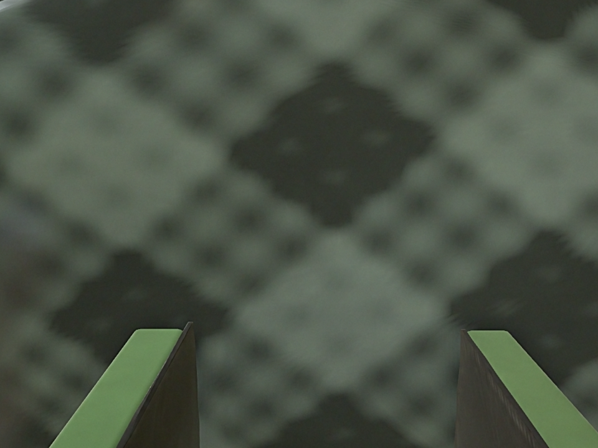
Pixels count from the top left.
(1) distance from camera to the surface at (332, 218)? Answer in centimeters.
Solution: 8.0 cm
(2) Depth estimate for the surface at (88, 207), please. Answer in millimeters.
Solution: 79 mm
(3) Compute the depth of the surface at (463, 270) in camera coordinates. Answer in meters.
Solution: 0.081 m
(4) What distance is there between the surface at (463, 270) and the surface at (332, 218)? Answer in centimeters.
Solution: 2.2 cm
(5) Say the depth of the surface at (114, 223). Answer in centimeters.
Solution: 8.0 cm
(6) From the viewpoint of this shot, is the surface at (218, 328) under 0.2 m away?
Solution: Yes
